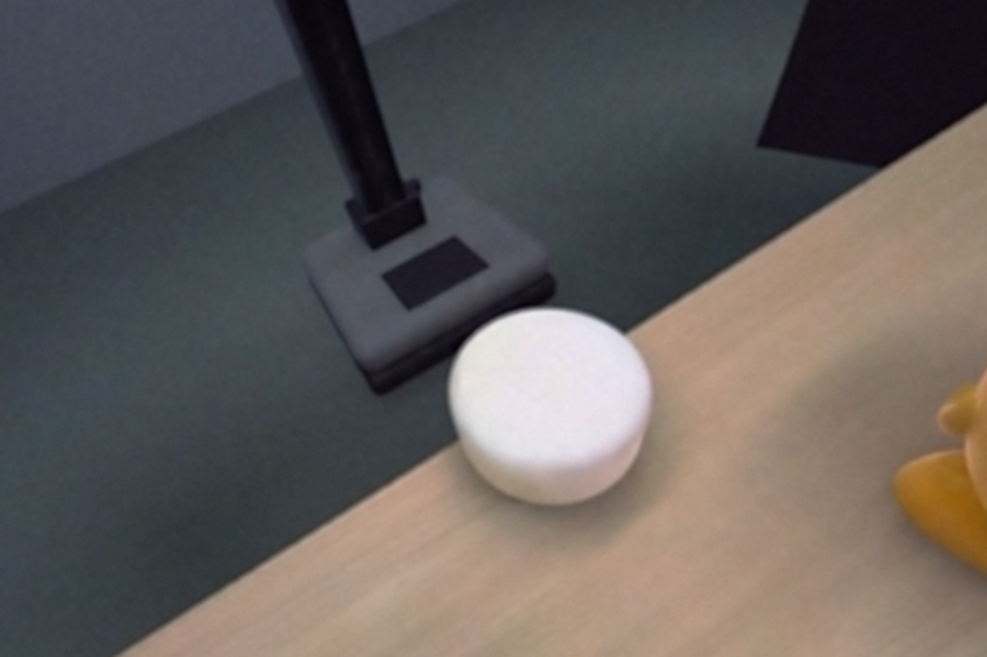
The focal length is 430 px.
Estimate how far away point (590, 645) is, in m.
0.124
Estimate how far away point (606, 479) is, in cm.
13.4
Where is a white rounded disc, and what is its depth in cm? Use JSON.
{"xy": [543, 397], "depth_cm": 13.4}
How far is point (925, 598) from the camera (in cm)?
11.4
